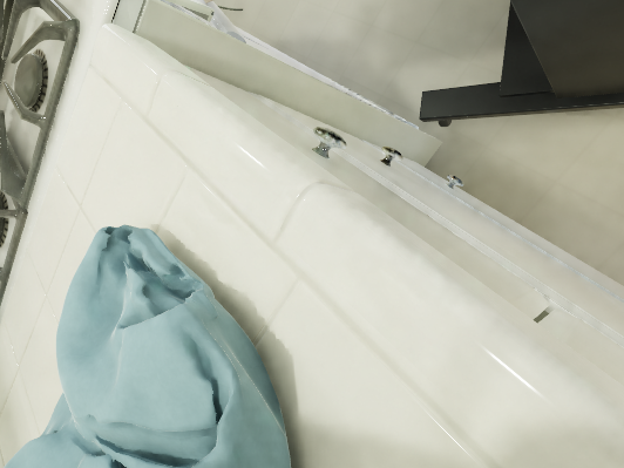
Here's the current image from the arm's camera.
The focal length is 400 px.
Query: Depth to the burner grate at pixel (x=67, y=25), please. Round it.
Result: 35 cm
Query: For this image, determine the depth of the surface at (x=155, y=402). Round it.
Result: 18 cm
Query: Estimate the distance that separates the burner grate at pixel (x=67, y=25) and the surface at (x=123, y=359). Round it.
Result: 35 cm
Query: Verify: the surface at (x=163, y=17) has smaller depth from the camera than the surface at (x=284, y=333).
Result: No
Query: the depth at the surface at (x=123, y=359)? Round it.
Result: 19 cm
Query: Depth order question: does the surface at (x=88, y=296) come after the surface at (x=519, y=404) going away from the camera?
Result: Yes
Query: Straight-line distance, the surface at (x=13, y=309) to the surface at (x=284, y=333)? Round it.
Result: 40 cm
